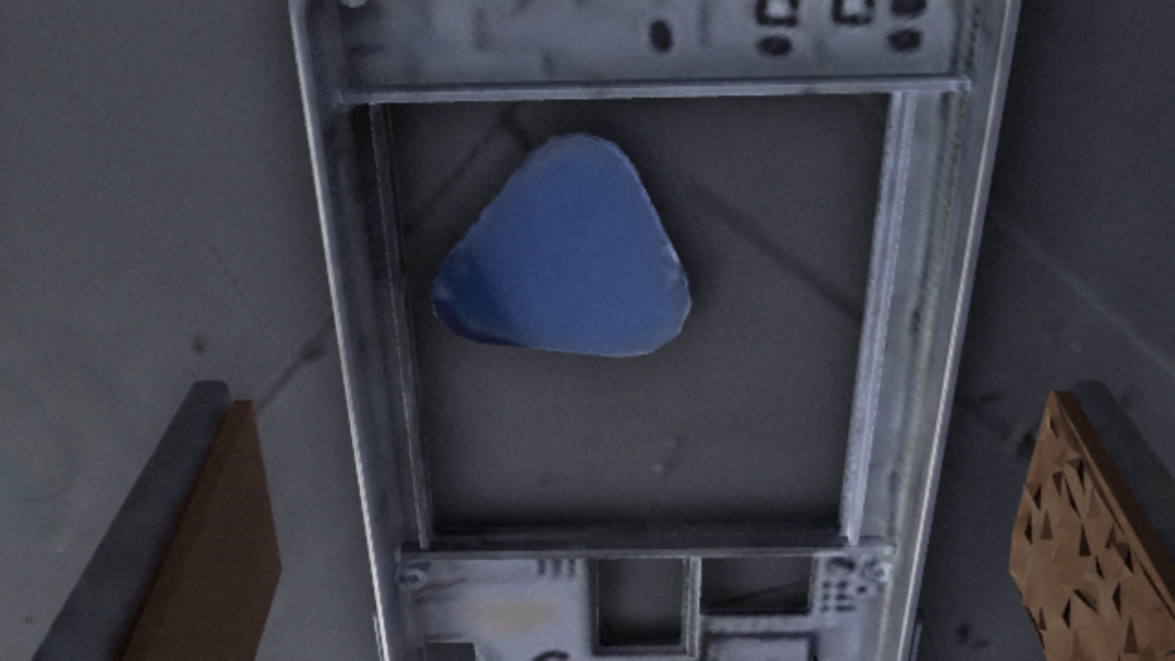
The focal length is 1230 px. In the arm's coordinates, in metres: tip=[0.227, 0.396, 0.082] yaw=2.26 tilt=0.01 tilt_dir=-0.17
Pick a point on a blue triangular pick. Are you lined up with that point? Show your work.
Blue triangular pick: at (531, 287)
Spot straight below the gripper: (640, 375)
Error right in the picture: about -0.014 m
Error up in the picture: about 0.015 m
Picture right, in the arm's axes = (cos(yaw), sin(yaw)) = (cos(2.26), sin(2.26)) = (-0.636, 0.772)
Picture up, in the arm's axes = (-sin(yaw), cos(yaw)) = (-0.772, -0.636)
Move = error right * picture right + error up * picture up = -0.014 * (-0.636, 0.772) + 0.015 * (-0.772, -0.636) = (-0.003, -0.020) m
New position = tip + move = (0.227, 0.396) + (-0.003, -0.020) = (0.224, 0.376) m
Distance to move = sqrt((-0.003)^2 + (-0.020)^2) = 0.02022 m
Lined up (within 0.02 m)? 0.02022 >= 0.02, so no
